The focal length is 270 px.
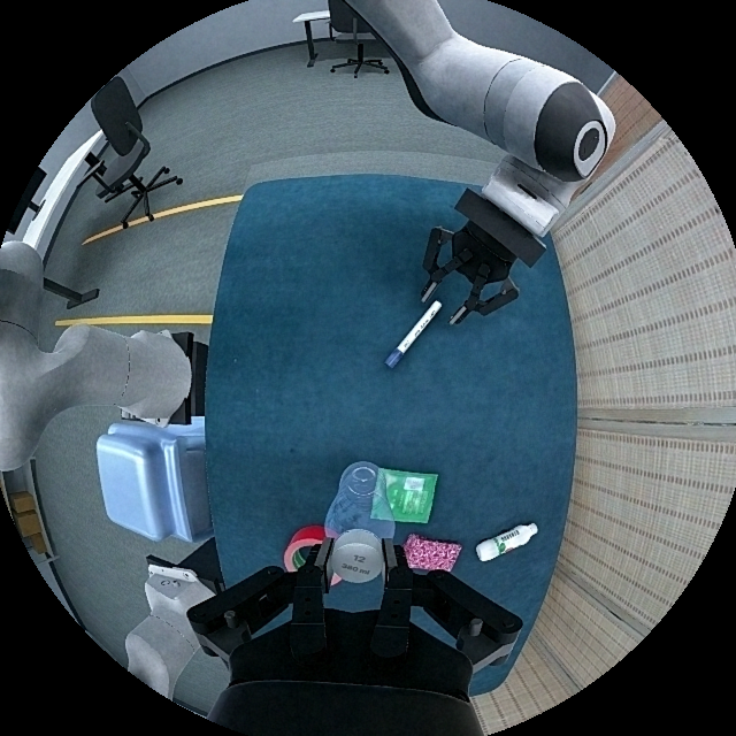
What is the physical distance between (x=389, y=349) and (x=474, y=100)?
354 millimetres

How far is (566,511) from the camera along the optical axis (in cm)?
38.1

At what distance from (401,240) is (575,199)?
42.6cm

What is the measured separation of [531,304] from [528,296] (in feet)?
0.056

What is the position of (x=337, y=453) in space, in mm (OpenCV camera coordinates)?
(-48, 134, 401)

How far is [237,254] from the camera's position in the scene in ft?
1.469

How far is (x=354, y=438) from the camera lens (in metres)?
0.405

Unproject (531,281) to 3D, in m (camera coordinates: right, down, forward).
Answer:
(0.325, -0.172, 0.440)

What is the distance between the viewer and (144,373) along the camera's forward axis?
0.298 meters

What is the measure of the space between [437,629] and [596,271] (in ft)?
2.664

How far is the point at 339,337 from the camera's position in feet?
1.394

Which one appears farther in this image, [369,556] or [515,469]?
[515,469]

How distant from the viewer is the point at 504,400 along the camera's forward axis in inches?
16.19

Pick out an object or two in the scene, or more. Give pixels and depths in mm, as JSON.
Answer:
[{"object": "clear bottle", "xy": [361, 490], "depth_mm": 202}, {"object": "small white bottle", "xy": [512, 536], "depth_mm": 351}]

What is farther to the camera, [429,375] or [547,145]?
[429,375]

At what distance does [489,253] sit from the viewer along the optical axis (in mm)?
271

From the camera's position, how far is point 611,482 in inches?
14.55
